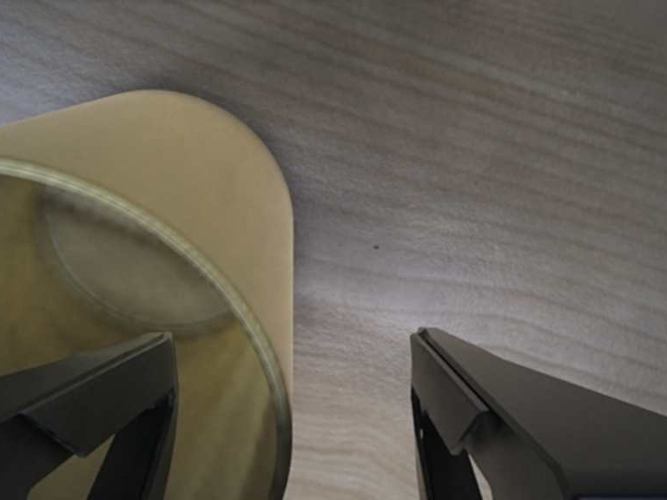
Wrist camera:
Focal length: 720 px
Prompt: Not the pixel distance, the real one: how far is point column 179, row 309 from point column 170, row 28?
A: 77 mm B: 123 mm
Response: A

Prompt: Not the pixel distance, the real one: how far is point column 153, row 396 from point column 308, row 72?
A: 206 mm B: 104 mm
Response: B

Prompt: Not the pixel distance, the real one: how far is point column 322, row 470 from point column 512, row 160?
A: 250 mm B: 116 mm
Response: B

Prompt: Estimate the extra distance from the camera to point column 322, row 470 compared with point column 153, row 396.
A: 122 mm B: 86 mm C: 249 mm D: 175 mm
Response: A

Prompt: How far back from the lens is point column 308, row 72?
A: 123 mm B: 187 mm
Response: B

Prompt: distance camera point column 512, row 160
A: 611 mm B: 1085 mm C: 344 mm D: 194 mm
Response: D

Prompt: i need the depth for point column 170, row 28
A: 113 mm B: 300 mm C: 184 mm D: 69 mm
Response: C

